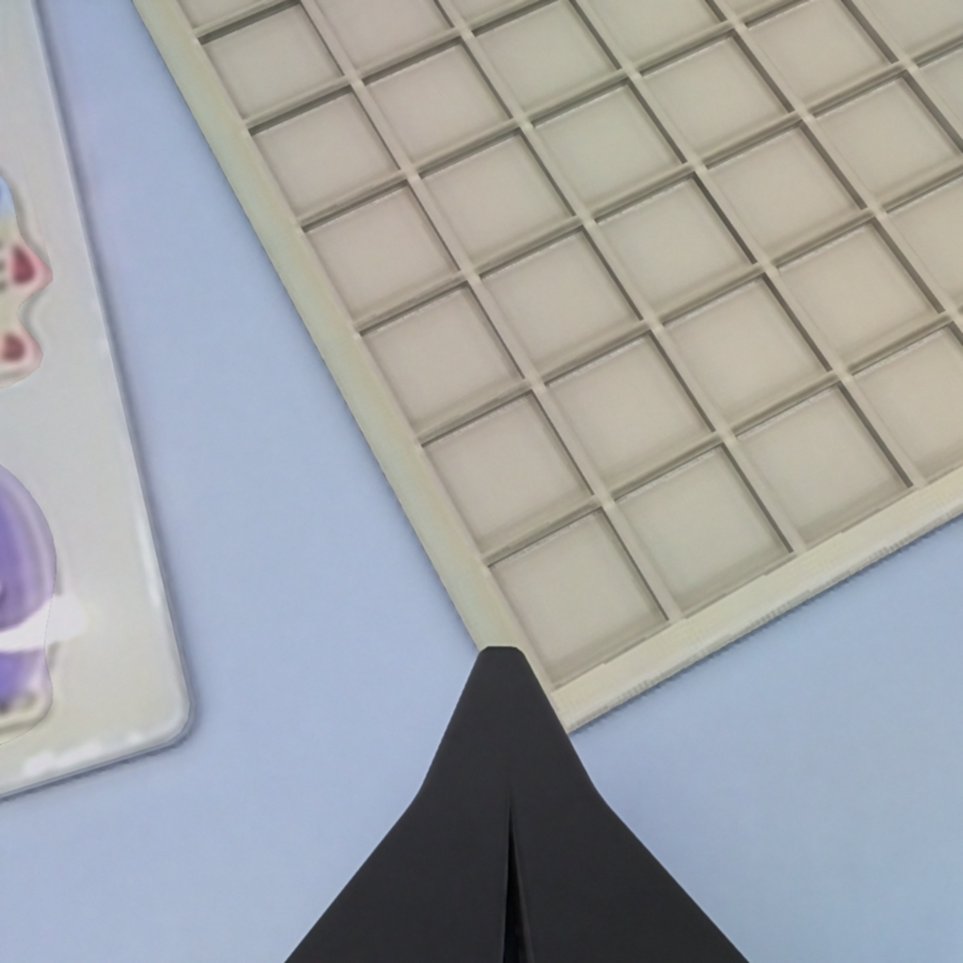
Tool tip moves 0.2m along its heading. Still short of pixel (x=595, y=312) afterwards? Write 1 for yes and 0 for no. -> 0
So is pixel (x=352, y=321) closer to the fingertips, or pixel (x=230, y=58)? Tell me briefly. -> In the comparison of pixel (x=352, y=321) and pixel (x=230, y=58), the gripper's nearest is pixel (x=352, y=321).
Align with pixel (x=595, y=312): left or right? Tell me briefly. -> To grasp pixel (x=595, y=312), the jaws have to slide right.
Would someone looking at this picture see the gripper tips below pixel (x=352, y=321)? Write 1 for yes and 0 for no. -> 1.
